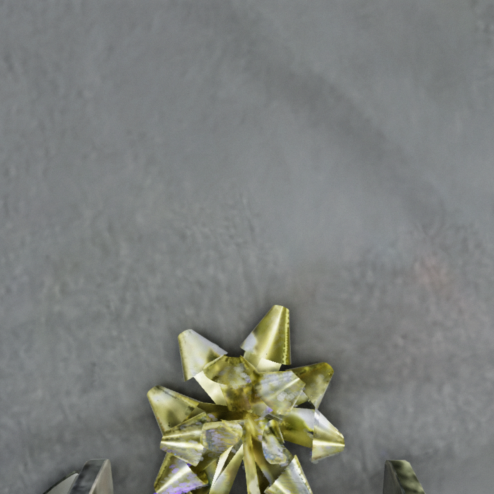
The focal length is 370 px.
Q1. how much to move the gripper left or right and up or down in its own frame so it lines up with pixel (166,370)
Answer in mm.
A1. Move 31 mm left and 22 mm up.

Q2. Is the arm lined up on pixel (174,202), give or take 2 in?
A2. No.

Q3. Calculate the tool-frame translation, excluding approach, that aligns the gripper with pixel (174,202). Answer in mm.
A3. Move the gripper 27 mm left and 86 mm up.

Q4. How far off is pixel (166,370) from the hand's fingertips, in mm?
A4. Close to 42 mm.

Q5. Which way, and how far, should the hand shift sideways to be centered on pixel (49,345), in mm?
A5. It comes to 76 mm left.

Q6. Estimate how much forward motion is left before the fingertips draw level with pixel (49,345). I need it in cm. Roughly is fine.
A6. That'd be 2 cm.

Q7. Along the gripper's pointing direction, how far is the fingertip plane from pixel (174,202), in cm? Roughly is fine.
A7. Roughly 3 cm.

